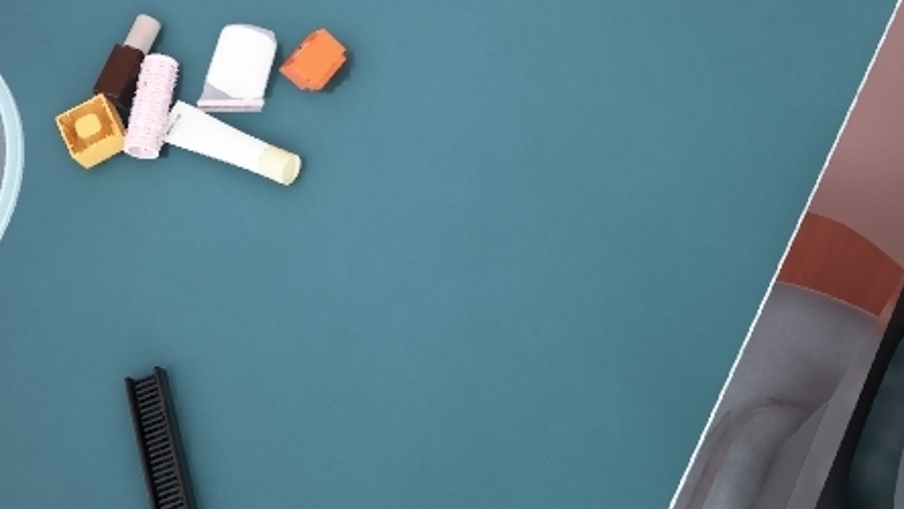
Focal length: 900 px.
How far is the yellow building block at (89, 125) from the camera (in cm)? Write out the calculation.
Real size ≈ 3.8 cm
Opposite edges: (79, 104), (106, 158)
Size in the image = √((106 - 79)² + (158 - 104)²) = 60 px
Depth = focal length · real size / size in the image = 900 · 3.8 / 60 = 57.0 cm
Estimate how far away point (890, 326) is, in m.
0.370
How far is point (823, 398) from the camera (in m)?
0.946
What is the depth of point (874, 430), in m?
0.333
